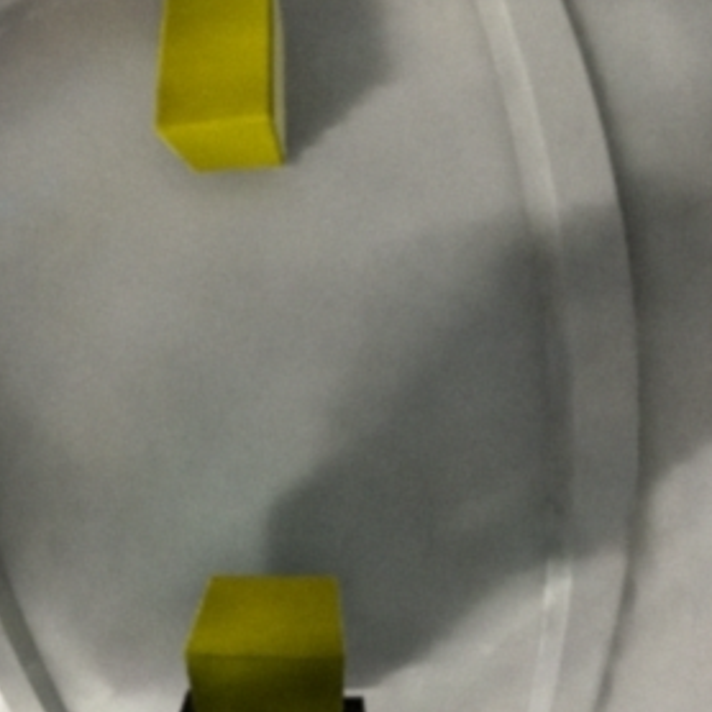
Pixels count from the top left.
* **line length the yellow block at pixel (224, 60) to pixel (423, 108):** 5.2 centimetres
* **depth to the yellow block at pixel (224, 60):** 7.3 centimetres
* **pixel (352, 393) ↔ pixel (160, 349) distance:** 4.6 centimetres
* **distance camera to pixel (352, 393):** 10.9 centimetres
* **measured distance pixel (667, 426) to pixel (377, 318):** 9.5 centimetres
